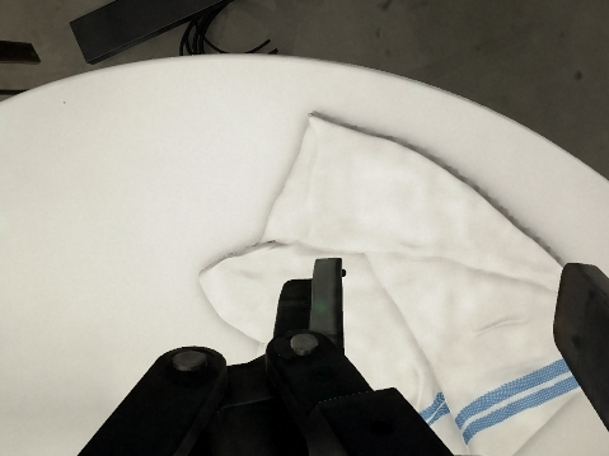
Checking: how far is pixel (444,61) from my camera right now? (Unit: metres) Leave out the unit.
1.149
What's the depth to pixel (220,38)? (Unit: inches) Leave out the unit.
46.5
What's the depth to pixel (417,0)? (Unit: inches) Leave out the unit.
44.5
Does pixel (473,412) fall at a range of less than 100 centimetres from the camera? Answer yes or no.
yes
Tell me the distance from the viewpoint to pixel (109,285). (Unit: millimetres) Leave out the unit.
539
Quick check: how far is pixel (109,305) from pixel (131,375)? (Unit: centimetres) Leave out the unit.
5.9
